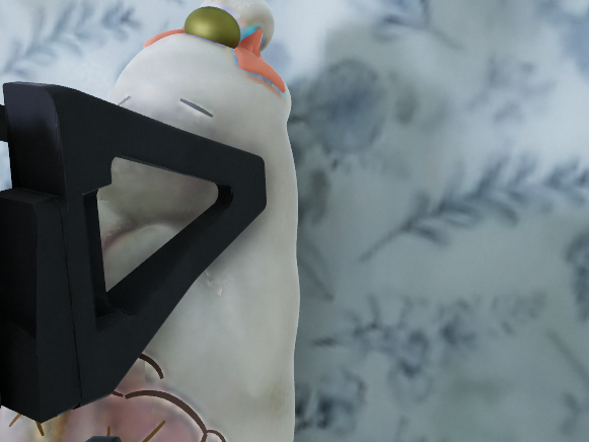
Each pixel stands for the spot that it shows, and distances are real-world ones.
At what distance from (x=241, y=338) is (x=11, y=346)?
0.237 ft

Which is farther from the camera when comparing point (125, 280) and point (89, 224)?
point (125, 280)

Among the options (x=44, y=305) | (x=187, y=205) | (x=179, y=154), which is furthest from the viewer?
(x=187, y=205)

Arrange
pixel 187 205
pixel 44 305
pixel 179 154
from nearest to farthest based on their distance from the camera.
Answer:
pixel 44 305, pixel 179 154, pixel 187 205

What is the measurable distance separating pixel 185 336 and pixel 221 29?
8.7 cm

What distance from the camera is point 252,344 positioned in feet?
0.819

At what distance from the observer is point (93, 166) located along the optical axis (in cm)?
18.9

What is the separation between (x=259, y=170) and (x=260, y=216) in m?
0.014

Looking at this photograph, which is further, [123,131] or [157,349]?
[157,349]

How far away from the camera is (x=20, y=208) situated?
184 millimetres

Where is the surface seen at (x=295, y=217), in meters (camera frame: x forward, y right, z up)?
(0.264, 0.000, 0.001)

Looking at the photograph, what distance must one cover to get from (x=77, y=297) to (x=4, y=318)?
0.020 metres

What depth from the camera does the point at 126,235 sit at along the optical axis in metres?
0.250

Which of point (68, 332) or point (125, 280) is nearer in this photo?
point (68, 332)

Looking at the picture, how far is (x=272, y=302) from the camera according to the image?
251 millimetres

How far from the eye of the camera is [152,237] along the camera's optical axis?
0.243 meters

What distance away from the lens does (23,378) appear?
0.188 meters

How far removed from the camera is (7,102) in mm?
192

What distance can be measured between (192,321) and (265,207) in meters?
0.036

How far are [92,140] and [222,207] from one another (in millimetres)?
56

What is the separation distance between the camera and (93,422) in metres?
0.239

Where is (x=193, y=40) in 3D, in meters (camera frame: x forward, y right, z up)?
(0.263, -0.028, 0.051)

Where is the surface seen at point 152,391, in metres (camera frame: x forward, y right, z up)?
(0.238, -0.036, -0.044)
